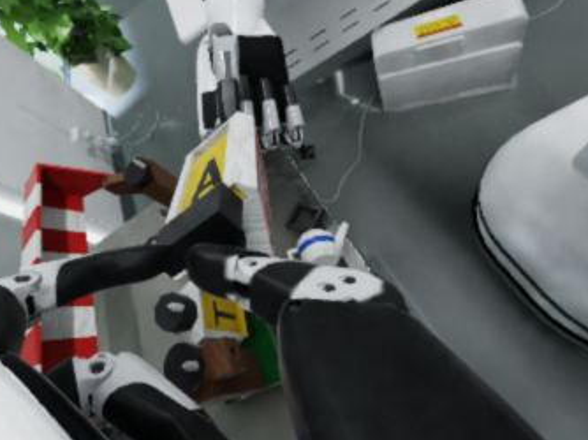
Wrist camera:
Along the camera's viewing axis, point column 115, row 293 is 0.443 m out.
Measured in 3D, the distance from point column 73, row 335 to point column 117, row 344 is 0.175 m.
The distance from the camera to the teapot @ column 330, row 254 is 0.344 m.
